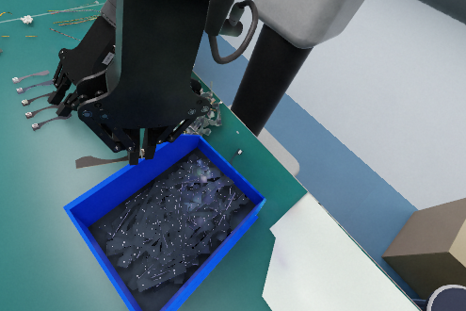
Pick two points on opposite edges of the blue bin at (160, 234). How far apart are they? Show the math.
True span ~ 18.8 cm
Edge pixels: (106, 274), (247, 181)
Span in the image = sqrt((247 - 106)**2 + (274 - 181)**2) = 169 px
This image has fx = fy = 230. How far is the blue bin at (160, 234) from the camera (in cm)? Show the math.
Distance from the camera = focal length * true span / span in the image = 230 * 18.8 / 169 = 25.6 cm
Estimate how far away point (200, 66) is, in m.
1.767
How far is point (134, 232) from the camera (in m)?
0.265
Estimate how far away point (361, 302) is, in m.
0.289
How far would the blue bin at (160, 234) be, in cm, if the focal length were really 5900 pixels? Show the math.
Distance from the camera = focal length * true span / span in the image = 5900 * 18.8 / 169 = 656.3 cm
